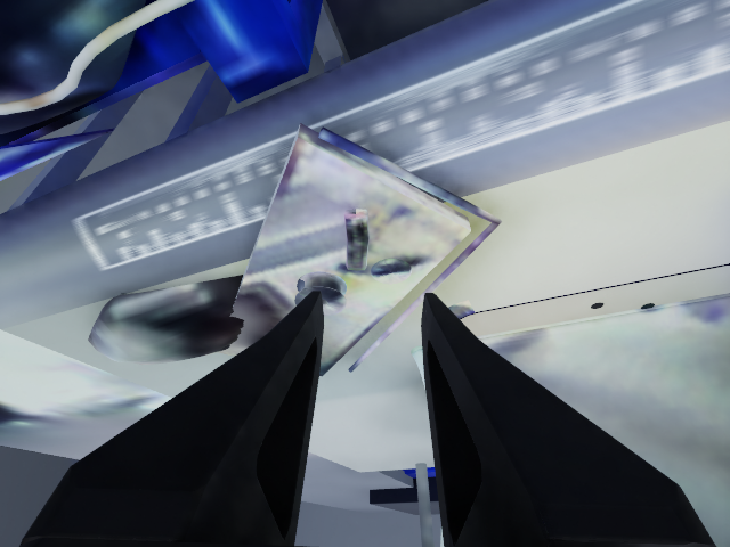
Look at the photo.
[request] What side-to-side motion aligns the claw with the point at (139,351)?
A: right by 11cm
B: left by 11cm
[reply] B: left by 11cm
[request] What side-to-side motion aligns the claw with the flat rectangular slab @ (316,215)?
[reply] left by 2cm
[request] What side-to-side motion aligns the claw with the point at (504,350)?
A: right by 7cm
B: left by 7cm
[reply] A: right by 7cm
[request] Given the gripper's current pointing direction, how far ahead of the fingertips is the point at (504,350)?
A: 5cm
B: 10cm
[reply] A: 5cm
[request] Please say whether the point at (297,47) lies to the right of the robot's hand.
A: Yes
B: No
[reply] B: No
